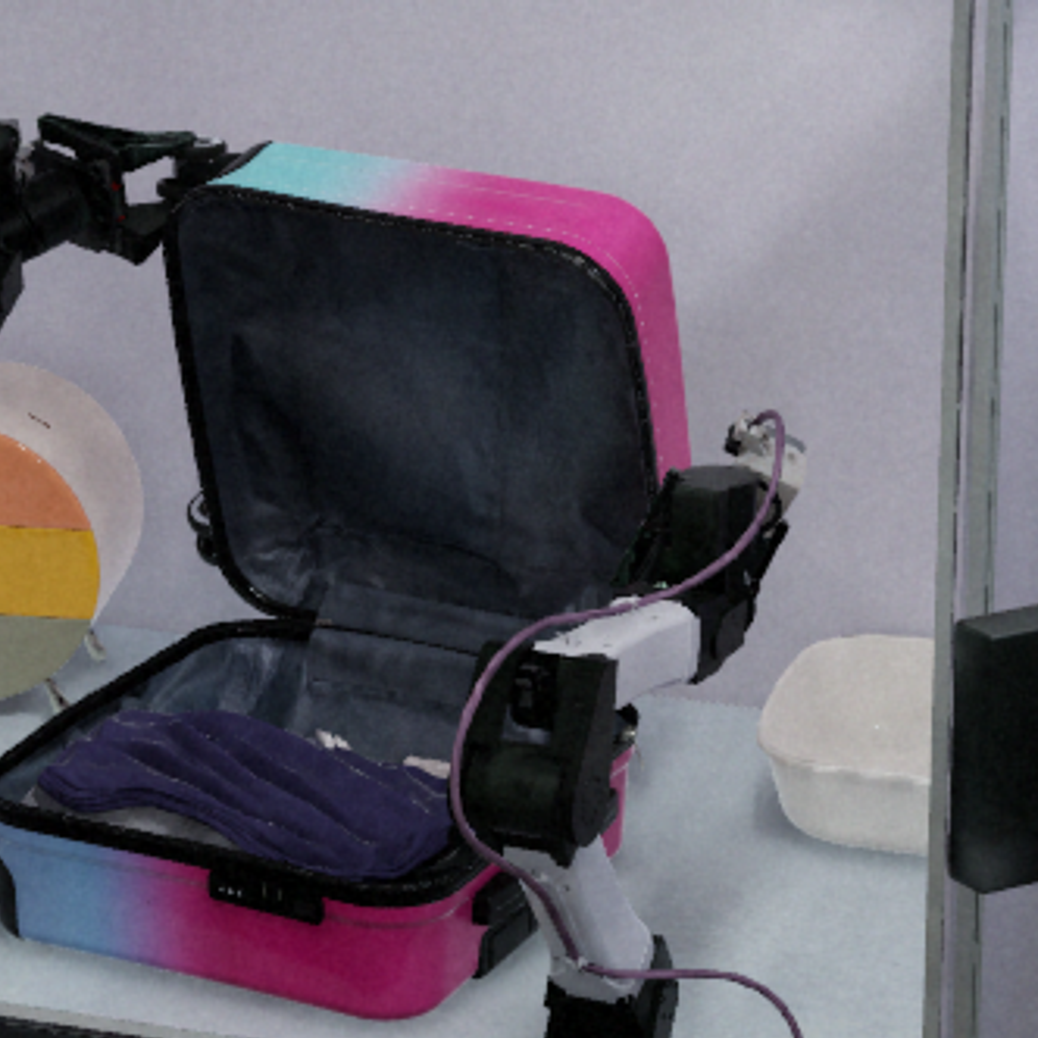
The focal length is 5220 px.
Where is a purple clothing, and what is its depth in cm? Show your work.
Pixel: (239, 767)
Opposite edges: (72, 741), (446, 834)
Apparent size = √((446 - 72)² + (834 - 741)²) = 385 px
Physical size ≈ 30.6 cm
Distance = focal length × physical size / apparent size = 5220 × 30.6 / 385 = 414.9 cm
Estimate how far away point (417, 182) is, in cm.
406.3
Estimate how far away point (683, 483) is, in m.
3.70
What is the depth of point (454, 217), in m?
4.01
